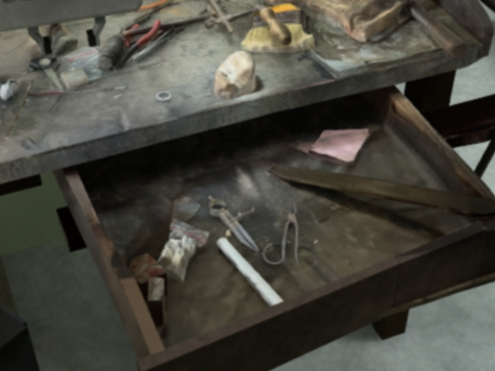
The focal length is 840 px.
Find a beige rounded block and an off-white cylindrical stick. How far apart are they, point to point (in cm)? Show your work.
Beige rounded block: pixel (237, 74), depth ≈ 114.1 cm
Off-white cylindrical stick: pixel (245, 268), depth ≈ 105.3 cm
Offset in the image plane ≈ 25.9 cm
Depth offset = 114.1 − 105.3 = 8.8 cm
Distance = √(offset in the image plane² + depth offset²) = √(25.9² + 8.8²) = 27.4 cm
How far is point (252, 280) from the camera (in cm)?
104.1
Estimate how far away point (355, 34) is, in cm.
123.0
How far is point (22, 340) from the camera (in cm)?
87.1
